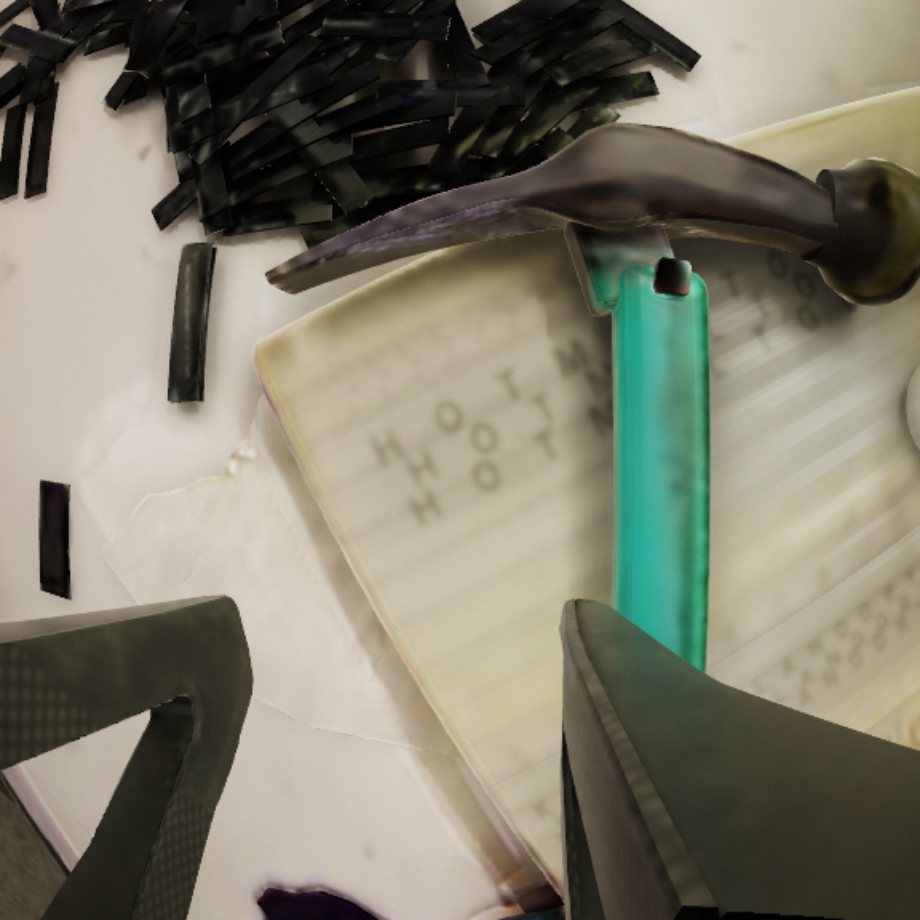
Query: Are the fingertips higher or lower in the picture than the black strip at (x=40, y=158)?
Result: Lower
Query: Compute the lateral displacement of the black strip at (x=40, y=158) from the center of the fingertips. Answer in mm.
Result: Left: 135 mm
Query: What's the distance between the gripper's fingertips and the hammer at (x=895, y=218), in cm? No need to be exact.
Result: 13 cm
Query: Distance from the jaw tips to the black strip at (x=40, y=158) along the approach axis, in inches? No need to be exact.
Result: 4 in
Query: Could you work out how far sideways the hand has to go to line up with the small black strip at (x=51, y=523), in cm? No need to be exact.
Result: Left: 12 cm
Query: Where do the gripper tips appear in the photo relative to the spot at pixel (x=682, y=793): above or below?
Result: Above
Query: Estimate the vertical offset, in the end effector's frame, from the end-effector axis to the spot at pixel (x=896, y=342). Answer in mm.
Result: Up: 28 mm
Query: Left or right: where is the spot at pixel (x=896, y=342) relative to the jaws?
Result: Right
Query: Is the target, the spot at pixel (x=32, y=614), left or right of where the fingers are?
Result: Left
